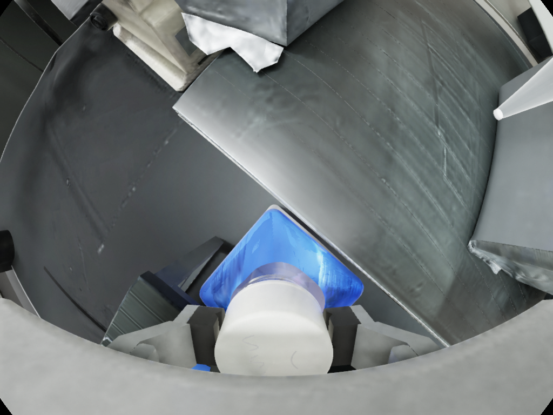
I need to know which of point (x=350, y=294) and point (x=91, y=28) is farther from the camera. point (x=91, y=28)
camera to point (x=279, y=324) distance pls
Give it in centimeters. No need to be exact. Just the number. 6
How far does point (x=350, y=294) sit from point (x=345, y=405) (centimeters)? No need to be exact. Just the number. 10
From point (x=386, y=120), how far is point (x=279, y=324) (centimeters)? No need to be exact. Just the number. 10
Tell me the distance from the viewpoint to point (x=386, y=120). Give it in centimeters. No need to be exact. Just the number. 10
